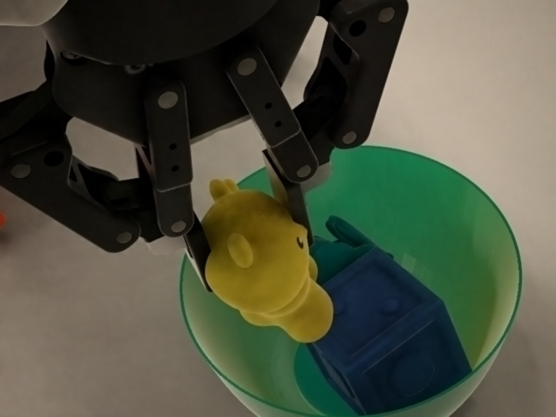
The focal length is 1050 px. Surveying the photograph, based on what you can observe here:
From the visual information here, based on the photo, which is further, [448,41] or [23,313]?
[448,41]

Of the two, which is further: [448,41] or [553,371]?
[448,41]

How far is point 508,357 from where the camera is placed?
52.1 cm

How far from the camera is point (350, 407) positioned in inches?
19.46

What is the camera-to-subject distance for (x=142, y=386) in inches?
21.14

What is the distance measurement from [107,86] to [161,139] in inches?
0.93

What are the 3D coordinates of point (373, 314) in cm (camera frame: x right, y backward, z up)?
(4.3, -46.6, -4.7)

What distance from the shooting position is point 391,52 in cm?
33.2

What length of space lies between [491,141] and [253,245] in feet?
0.972

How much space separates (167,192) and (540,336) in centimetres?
26.4

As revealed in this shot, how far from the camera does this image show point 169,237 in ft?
1.171

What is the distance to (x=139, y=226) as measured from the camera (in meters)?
0.342

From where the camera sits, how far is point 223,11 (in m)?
0.266

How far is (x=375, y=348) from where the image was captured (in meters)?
0.448

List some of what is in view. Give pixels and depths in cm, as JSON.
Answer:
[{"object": "yellow toy animal", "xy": [252, 228], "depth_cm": 36.1}]

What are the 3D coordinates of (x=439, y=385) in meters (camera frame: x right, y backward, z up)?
(0.074, -0.479, -0.081)

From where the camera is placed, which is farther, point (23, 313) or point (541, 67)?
point (541, 67)

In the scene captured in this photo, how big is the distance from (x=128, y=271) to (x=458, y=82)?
9.29 inches
